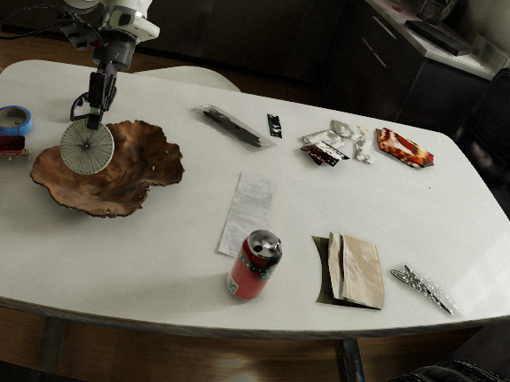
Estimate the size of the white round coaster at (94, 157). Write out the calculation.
True size ~ 8.3 cm
Edge pixels: (79, 173), (91, 129)
Size in pixels = sqrt((91 - 79)**2 + (173 - 129)**2) = 46 px
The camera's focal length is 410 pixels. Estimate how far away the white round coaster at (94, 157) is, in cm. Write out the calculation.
Depth = focal length * true size / size in pixels = 410 * 8.3 / 46 = 74.0 cm
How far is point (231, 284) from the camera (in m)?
0.651
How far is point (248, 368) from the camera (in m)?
1.254
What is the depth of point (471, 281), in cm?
79.9
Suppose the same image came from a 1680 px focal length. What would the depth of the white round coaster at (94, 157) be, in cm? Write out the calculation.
Depth = focal length * true size / size in pixels = 1680 * 8.3 / 46 = 303.1 cm
